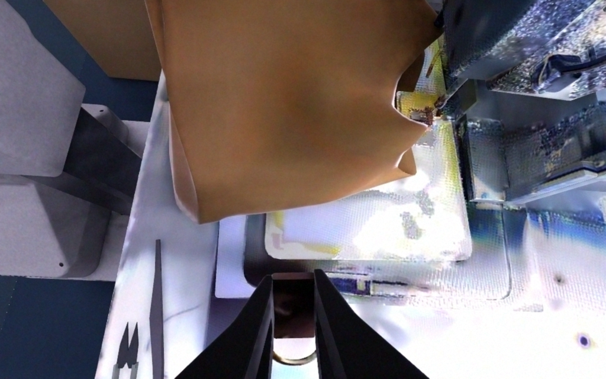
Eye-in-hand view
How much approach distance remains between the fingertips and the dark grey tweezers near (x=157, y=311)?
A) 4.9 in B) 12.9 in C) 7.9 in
A
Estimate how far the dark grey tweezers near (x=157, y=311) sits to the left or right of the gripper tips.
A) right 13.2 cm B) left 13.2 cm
B
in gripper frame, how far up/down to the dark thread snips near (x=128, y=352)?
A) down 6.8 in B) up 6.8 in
A
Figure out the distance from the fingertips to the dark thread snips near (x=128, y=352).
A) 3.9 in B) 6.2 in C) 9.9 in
C
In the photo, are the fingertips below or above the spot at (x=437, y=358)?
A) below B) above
B
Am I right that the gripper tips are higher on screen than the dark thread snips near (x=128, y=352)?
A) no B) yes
B
